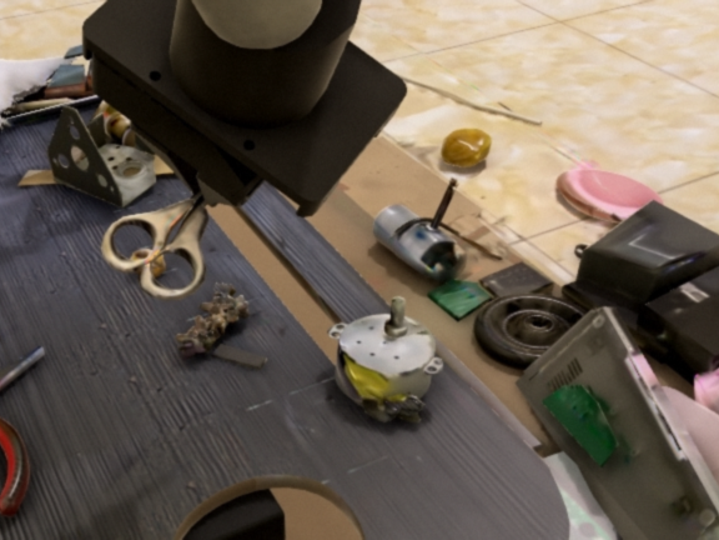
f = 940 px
What's the length of the vector from the grey plastic casing located at (655, 486) to the cream handled scissors located at (192, 215)? A rough figure will do. Approx. 45 cm.
Say the depth of the grey plastic casing located at (655, 486). A rough figure will do. Approx. 70 cm.
Check the photo: how much farther is pixel (484, 168) than pixel (66, 496)? A rough figure will do. Approx. 77 cm.
